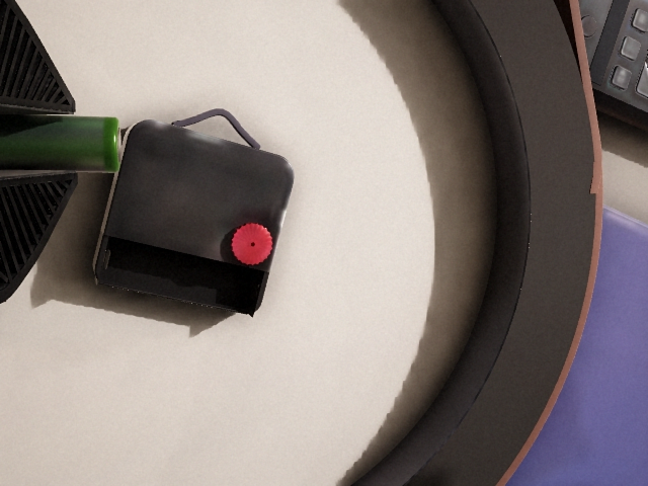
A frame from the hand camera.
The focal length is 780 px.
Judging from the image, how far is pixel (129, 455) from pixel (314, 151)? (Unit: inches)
5.0 inches

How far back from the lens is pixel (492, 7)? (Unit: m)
0.276 metres

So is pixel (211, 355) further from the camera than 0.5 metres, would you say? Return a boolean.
False

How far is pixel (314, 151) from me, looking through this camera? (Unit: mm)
285 millimetres

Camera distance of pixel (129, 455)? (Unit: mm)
275 millimetres

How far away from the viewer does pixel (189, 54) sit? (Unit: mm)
267 millimetres

